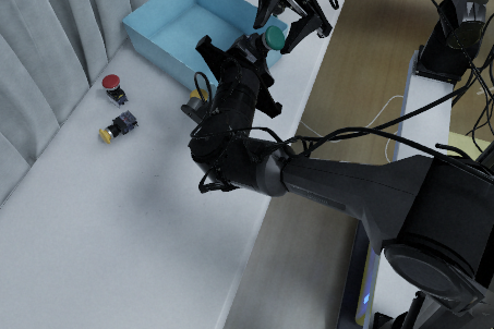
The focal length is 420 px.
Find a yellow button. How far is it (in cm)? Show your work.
Location: (124, 121)
Endpoints: (102, 139), (134, 116)
Apparent span = √((134 - 102)² + (139 - 116)²) = 39 px
True span ≈ 8.0 cm
Depth = focal length × true span / apparent span = 420 × 8.0 / 39 = 86.2 cm
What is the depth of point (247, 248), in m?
0.752
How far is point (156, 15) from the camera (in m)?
1.039
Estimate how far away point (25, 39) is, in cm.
72.1
